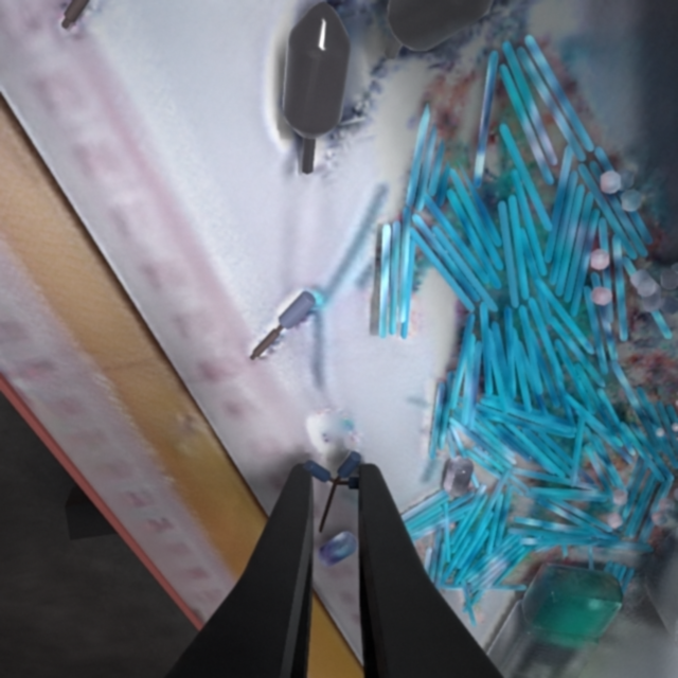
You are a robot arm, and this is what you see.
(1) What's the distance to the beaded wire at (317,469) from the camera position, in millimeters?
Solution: 126 mm
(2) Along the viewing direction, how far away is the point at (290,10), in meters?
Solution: 0.092 m
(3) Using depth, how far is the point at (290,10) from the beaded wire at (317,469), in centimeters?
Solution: 7.3 cm
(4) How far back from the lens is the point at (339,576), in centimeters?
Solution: 16.2 cm
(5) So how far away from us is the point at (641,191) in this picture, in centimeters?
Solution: 10.7 cm
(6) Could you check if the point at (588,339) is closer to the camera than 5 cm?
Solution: No
